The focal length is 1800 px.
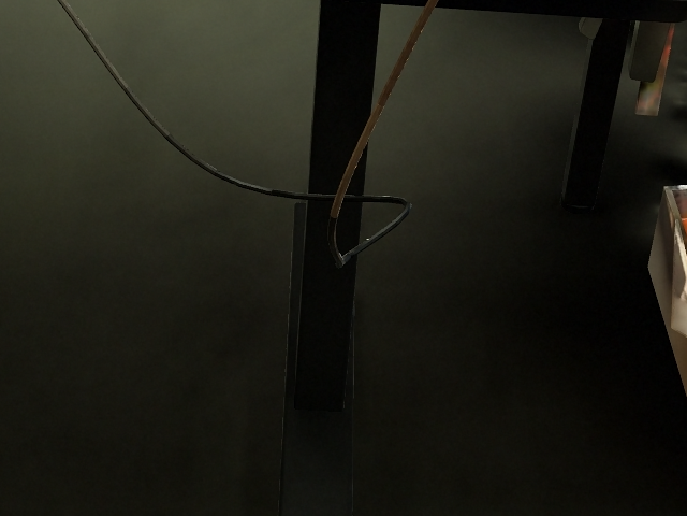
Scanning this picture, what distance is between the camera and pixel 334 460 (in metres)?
1.74

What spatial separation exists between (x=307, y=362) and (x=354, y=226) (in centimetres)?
17.6

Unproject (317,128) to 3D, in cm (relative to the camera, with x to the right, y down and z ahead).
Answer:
(-2.3, -11.3, 156.8)

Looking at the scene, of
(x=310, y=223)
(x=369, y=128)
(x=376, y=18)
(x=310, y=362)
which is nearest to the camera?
(x=369, y=128)

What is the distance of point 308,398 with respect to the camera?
177.8cm

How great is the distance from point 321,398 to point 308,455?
0.212 feet

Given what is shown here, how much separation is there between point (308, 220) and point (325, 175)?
5.4 cm

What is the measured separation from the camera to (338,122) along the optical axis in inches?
61.54

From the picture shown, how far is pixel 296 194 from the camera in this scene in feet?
3.74

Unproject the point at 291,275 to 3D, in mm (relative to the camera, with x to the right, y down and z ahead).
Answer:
(-56, 19, 1947)

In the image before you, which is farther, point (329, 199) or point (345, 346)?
point (345, 346)

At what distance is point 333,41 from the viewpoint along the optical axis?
1510mm

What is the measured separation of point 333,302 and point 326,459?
0.519 ft

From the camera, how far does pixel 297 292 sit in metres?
1.92

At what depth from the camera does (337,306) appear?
1701 millimetres

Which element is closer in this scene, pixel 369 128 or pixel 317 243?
pixel 369 128

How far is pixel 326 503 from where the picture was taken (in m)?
1.70

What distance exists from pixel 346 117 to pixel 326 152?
4.1 cm

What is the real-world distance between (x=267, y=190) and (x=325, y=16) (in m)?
0.39

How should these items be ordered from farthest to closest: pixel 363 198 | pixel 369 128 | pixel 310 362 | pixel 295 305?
pixel 295 305 → pixel 310 362 → pixel 363 198 → pixel 369 128

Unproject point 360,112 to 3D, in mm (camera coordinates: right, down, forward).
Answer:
(14, -126, 1556)

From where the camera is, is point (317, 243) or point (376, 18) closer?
point (376, 18)

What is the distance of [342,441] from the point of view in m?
1.76
